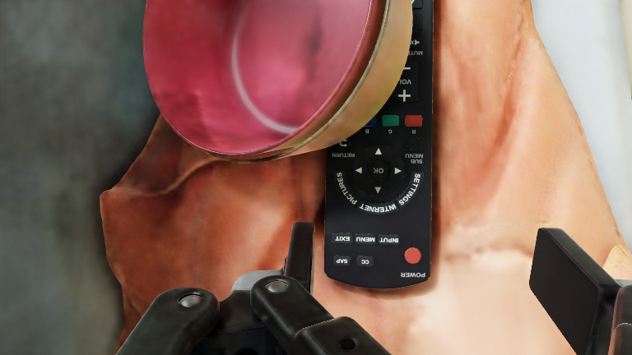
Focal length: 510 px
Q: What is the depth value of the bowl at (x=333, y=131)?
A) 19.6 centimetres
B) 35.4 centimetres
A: A) 19.6 centimetres
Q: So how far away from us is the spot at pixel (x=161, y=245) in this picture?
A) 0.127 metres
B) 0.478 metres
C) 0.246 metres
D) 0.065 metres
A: C) 0.246 metres
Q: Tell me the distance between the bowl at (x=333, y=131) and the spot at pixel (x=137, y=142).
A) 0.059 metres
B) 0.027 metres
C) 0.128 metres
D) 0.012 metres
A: C) 0.128 metres
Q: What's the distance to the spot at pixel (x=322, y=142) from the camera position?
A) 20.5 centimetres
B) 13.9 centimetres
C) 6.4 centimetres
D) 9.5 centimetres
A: A) 20.5 centimetres
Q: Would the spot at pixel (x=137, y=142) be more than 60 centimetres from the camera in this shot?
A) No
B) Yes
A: A) No
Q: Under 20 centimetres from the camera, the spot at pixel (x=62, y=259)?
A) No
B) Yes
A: A) No
